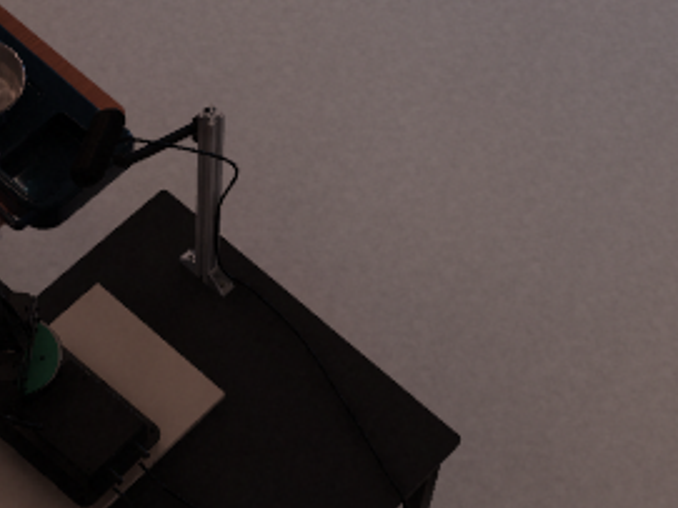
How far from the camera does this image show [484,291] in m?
3.36

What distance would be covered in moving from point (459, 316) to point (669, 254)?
14.35 inches

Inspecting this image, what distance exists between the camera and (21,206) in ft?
8.23

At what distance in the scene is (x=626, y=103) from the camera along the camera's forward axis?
3.56m

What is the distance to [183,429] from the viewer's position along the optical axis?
7.931 feet

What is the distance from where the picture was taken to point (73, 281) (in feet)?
8.24

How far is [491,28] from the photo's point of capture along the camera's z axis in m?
3.62

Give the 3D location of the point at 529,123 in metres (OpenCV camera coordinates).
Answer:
(0.313, -0.214, 3.523)

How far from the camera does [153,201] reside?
2573mm

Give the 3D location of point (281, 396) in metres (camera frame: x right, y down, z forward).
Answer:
(-0.065, 0.162, 2.456)

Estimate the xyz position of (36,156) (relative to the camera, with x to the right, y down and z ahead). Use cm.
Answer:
(-36.0, -11.6, 256.9)

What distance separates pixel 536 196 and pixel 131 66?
69.6 cm

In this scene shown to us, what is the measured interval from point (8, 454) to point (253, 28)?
135.0 centimetres

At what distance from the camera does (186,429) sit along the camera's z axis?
2.42m

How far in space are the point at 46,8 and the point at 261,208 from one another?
52.0cm

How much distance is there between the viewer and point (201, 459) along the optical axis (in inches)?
94.94

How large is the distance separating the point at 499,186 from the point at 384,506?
3.772 feet

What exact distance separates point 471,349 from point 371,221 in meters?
0.27
